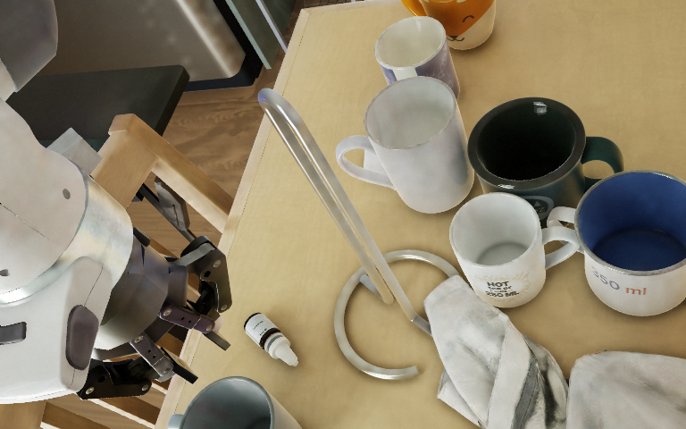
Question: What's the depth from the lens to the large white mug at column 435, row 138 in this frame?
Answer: Estimated at 604mm.

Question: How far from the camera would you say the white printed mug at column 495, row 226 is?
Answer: Close to 635mm.

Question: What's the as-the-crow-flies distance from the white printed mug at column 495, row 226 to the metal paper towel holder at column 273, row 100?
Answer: They're about 300mm apart.

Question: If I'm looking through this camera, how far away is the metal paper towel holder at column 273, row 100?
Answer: Depth: 413mm.

